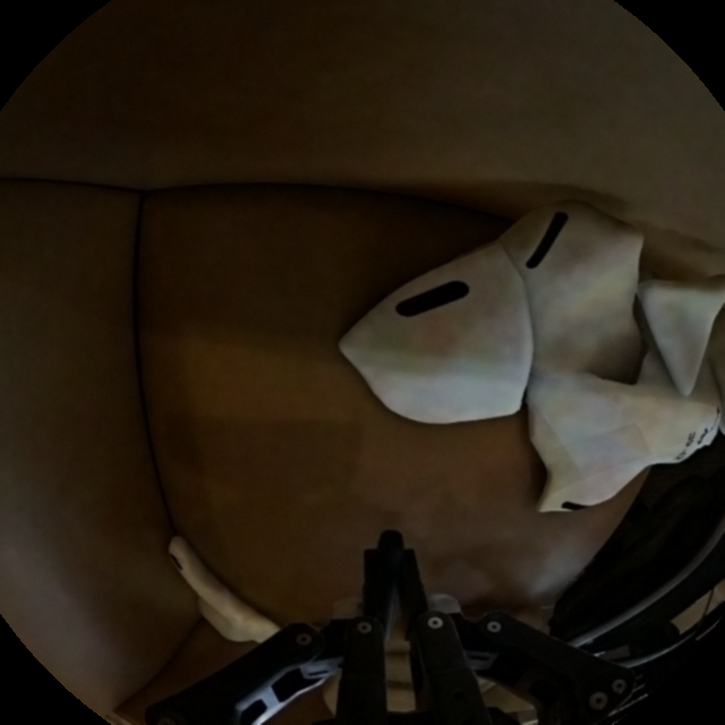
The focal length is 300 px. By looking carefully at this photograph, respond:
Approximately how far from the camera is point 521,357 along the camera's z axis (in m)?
0.12

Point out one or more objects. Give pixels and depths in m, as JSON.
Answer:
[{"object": "black backpack", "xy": [595, 596], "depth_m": 0.208}, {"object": "white cloth", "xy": [225, 605], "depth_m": 0.237}]

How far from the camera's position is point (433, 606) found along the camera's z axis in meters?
0.08

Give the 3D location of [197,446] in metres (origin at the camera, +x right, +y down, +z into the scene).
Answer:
(-0.124, 0.064, 0.200)

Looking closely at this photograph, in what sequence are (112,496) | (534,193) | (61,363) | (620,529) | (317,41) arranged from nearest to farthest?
(317,41) → (534,193) → (61,363) → (112,496) → (620,529)

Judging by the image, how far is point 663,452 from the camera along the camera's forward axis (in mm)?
104

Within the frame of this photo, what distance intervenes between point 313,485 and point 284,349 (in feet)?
0.31

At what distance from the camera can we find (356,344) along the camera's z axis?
16.6 cm

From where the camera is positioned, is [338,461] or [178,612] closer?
[338,461]

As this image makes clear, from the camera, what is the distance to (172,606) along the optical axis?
240 millimetres

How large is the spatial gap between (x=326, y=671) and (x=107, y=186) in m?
0.28

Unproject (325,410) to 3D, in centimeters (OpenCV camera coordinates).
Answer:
(-2.2, 2.9, 18.3)

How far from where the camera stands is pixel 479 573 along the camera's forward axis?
200 millimetres

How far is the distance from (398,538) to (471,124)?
14.5 cm

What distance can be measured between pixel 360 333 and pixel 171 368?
14.1 centimetres

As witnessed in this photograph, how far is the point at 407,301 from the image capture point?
0.15m

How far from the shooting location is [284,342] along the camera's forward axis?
176 millimetres

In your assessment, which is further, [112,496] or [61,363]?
[112,496]
